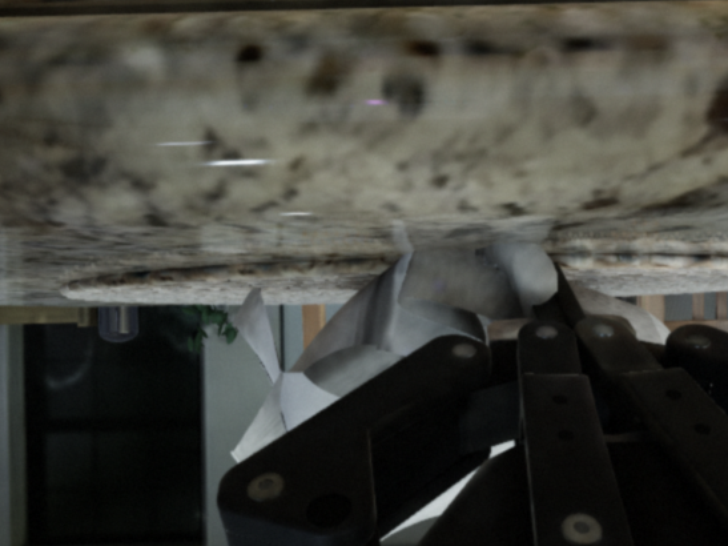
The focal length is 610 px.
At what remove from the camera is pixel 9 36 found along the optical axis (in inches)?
4.14

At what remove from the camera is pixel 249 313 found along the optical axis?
21.7 cm

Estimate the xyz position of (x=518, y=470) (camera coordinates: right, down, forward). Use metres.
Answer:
(0.024, 0.031, 0.092)

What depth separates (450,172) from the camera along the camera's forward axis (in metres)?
0.095

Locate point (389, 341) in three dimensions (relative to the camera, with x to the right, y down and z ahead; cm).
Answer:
(0.7, 1.8, 16.4)

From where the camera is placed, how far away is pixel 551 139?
0.294ft

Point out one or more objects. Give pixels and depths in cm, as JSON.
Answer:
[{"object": "round placemat", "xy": [305, 273], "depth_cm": 17.7}]

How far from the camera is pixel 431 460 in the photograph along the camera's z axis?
0.380ft

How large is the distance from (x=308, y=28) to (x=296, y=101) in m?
0.012

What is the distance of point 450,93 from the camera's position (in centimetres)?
9.1

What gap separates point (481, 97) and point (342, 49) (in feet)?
0.072

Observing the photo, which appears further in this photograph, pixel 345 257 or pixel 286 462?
pixel 345 257

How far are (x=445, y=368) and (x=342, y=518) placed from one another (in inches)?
1.57

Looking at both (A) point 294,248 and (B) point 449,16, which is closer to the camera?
(B) point 449,16

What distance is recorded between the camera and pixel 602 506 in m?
0.075

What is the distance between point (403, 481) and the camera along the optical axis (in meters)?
0.112

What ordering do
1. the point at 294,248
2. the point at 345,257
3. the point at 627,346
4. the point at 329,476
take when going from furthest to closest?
the point at 345,257 → the point at 294,248 → the point at 627,346 → the point at 329,476
